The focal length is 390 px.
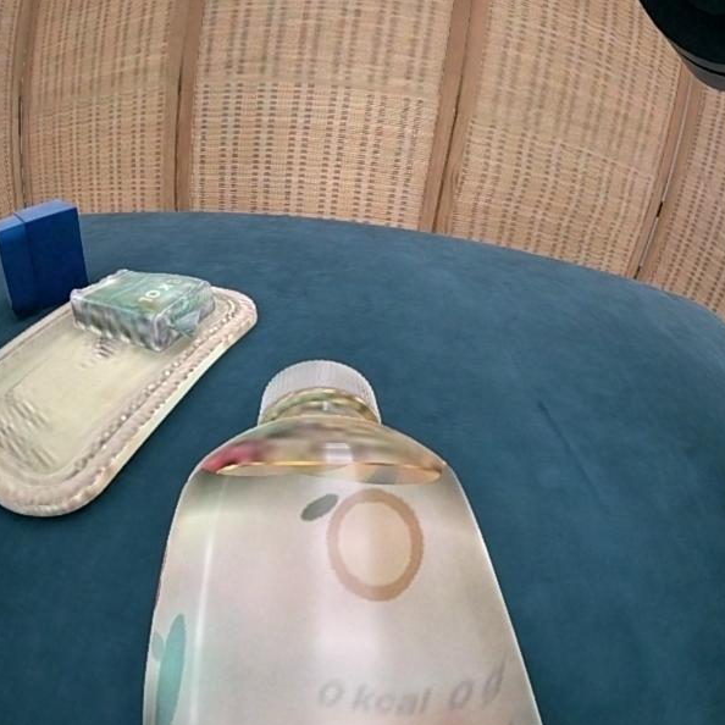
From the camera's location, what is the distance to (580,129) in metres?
0.577

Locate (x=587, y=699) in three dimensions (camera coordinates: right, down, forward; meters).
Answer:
(0.065, 0.098, 0.070)

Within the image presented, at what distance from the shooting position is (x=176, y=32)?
1.528ft

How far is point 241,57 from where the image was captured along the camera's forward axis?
0.509 m

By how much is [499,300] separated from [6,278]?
0.354m

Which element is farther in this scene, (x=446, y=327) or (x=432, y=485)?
(x=446, y=327)

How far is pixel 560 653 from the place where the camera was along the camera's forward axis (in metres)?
0.084

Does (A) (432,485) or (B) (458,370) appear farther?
(B) (458,370)

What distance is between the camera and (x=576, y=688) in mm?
74

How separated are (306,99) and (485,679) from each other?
0.725 m

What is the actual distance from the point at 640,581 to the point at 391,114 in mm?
696

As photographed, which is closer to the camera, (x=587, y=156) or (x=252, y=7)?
(x=252, y=7)

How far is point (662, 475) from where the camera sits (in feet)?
0.492

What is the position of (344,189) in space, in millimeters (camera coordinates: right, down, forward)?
(-32, -309, 656)

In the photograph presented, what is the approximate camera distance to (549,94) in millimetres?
545

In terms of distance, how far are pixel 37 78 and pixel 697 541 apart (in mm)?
1208

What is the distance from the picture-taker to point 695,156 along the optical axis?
518 mm

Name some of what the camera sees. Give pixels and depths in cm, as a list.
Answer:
- blue block (57, 265): 20.0 cm
- white rectangular container lid (89, 394): 14.6 cm
- green tissue packet (160, 313): 17.3 cm
